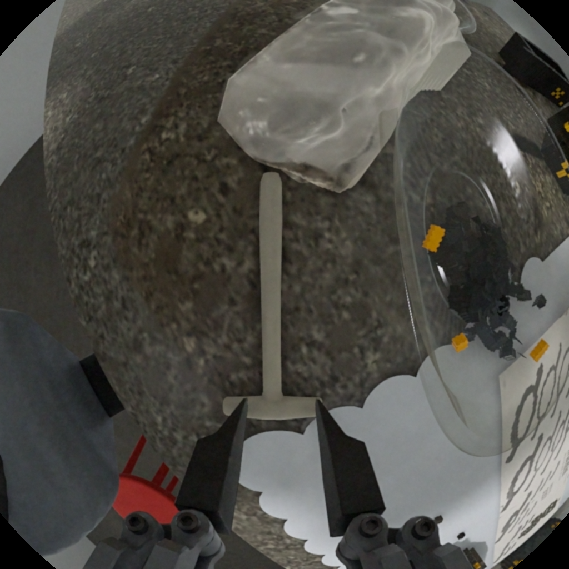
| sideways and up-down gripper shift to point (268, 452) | Left 8 mm; down 56 mm |
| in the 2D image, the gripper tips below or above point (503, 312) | Below |
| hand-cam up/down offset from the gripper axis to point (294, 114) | Up 120 mm |
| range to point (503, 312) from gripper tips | 145 mm |
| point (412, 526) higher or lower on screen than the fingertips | Lower |
